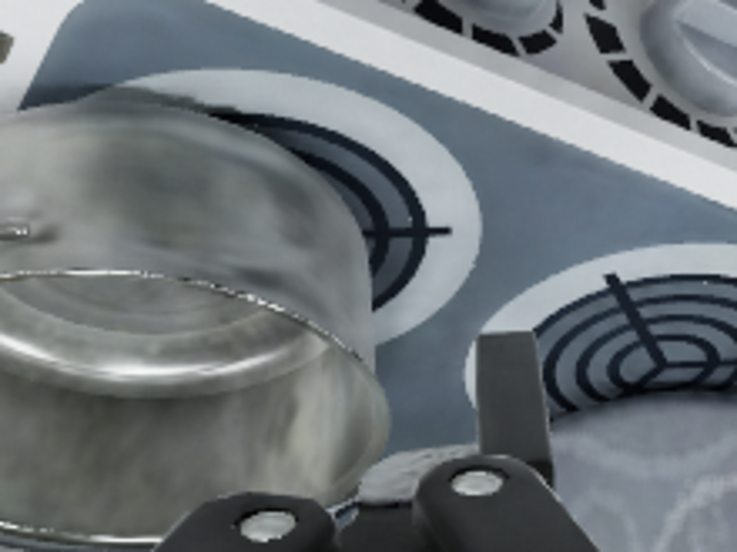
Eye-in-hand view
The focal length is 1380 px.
Query: Out of the spot at (514, 21) and the spot at (323, 11), which one is the farther away? Format: JSON
Result: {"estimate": "spot at (514, 21)"}
Query: The spot at (299, 510) or the silver pot at (65, 362), which one's closer? Format: JSON
Result: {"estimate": "spot at (299, 510)"}
Query: How far from the camera would you say the spot at (537, 516) is? [m] No need to be exact. Format: JSON
Result: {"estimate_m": 0.12}
Query: How distant is the silver pot at (65, 362) from the spot at (112, 526)? [m] No need to be exact. Format: JSON
Result: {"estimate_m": 0.05}
Query: So how far away from us is the spot at (671, 235) in this picture? [m] No need to be exact. Format: JSON
Result: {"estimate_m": 0.35}
